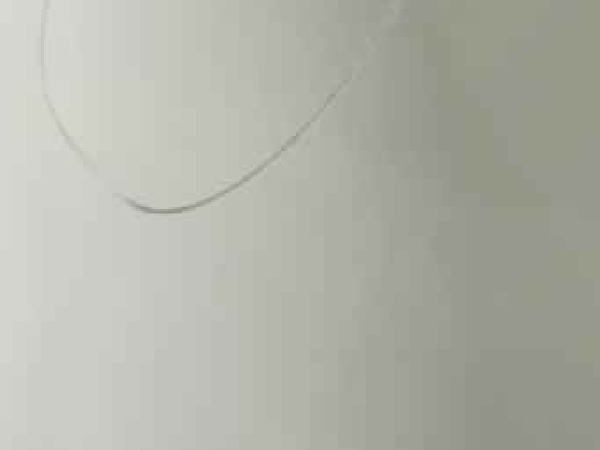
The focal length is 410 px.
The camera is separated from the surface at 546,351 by 75mm.
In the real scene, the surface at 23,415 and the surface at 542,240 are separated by 241mm, point to point.
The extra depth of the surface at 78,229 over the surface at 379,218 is 86mm.
